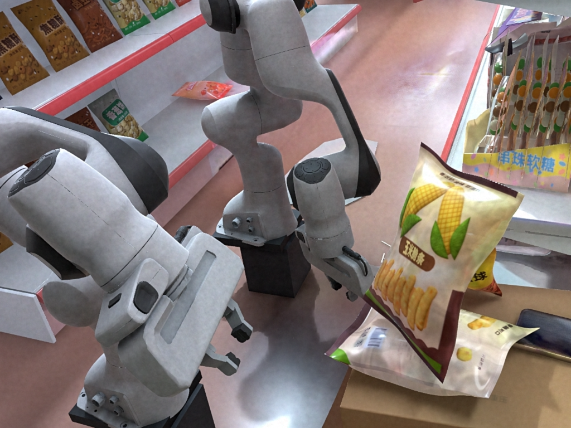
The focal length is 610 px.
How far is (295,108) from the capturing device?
1.48 m

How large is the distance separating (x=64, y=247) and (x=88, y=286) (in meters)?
0.35

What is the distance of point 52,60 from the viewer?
1.88m

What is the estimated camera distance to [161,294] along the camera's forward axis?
0.60 m

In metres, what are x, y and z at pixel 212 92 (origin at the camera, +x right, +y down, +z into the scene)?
(-0.302, -0.504, 2.544)

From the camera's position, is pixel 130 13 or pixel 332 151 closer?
pixel 130 13

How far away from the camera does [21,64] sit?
1.77 meters

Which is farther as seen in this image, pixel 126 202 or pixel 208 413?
pixel 208 413

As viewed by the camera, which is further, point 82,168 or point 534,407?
point 534,407

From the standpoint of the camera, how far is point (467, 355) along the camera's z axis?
2.531 ft

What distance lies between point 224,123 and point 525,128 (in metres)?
0.70

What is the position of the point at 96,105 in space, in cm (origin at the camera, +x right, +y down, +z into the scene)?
(-67.3, -38.6, 217.9)

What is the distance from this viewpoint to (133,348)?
0.58 metres

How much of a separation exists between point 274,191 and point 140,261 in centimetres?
96.4

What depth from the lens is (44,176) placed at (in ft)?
1.92

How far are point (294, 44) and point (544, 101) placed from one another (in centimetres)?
44.9

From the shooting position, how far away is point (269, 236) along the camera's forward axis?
5.252ft
